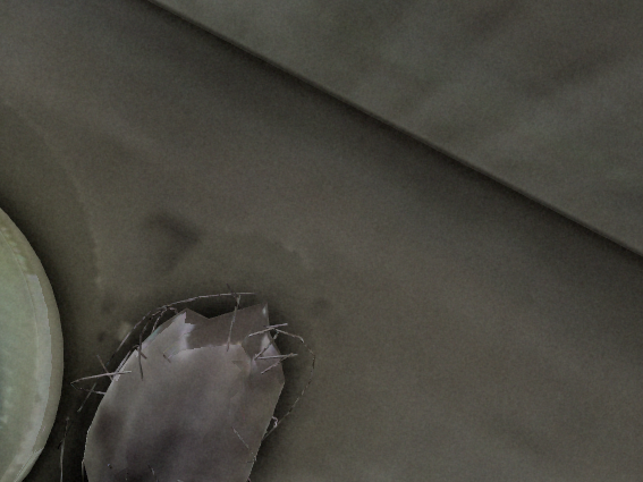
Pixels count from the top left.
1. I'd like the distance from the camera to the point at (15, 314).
4.2 in.
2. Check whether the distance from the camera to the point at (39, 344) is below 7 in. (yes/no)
Yes.
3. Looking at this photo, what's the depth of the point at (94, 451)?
4.3 in.
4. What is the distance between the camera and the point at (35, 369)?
4.2 in.
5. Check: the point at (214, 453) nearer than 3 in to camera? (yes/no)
No.
